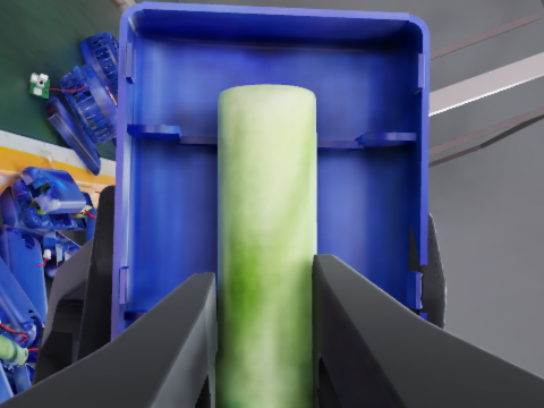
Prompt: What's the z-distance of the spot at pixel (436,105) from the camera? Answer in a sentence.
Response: The spot at pixel (436,105) appears at a camera distance of 128.9 centimetres.

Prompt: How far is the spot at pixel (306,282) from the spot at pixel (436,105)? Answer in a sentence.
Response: The Euclidean distance from the spot at pixel (306,282) to the spot at pixel (436,105) measures 123.6 centimetres.

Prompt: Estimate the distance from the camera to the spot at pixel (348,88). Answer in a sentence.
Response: From the viewpoint of this photo, the spot at pixel (348,88) is 11.3 centimetres away.

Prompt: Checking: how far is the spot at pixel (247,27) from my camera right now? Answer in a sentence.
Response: The spot at pixel (247,27) lies at roughly 10.7 centimetres from the camera.

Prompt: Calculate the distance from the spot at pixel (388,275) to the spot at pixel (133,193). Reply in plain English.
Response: Straight-line distance, the spot at pixel (388,275) to the spot at pixel (133,193): 4.0 centimetres.

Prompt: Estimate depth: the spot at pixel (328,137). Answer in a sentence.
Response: Along the camera's viewing axis, the spot at pixel (328,137) is 11.3 centimetres out.

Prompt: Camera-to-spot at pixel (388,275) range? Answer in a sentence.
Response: The camera depth at the spot at pixel (388,275) is 11.0 centimetres.

